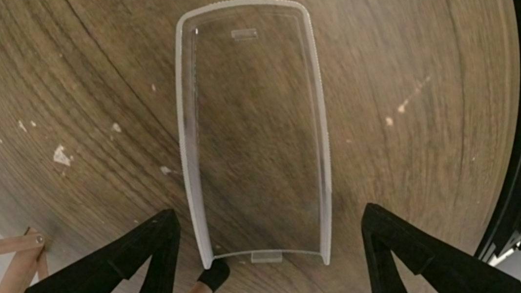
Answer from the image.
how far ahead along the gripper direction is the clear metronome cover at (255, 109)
1.1 cm.
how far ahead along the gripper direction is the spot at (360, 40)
1.2 cm.
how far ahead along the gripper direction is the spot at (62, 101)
1.1 cm.
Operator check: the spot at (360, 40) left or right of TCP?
Right.
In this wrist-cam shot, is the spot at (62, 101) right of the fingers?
Nope.
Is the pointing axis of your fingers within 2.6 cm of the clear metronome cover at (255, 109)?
Nope.
